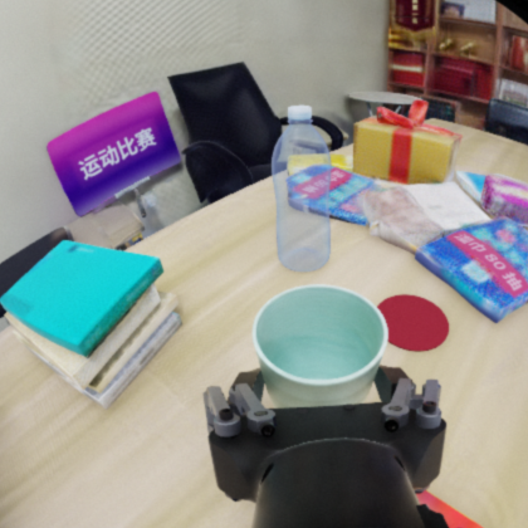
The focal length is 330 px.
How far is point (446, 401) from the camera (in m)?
0.292
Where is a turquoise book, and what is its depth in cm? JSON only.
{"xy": [58, 291], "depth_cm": 30.2}
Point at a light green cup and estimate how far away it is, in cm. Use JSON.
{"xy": [336, 338], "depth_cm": 24.8}
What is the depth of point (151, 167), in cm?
147.5
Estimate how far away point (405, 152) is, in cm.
60.7
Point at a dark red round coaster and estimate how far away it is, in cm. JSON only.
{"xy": [414, 322], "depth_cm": 37.1}
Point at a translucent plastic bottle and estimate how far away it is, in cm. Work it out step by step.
Position in the image: (311, 194)
Edges: (275, 195), (329, 195)
Span in the image = 329 − 275 = 54 px
True span ≈ 6.5 cm
Distance = focal length × true span / span in the image = 330 × 6.5 / 54 = 39.7 cm
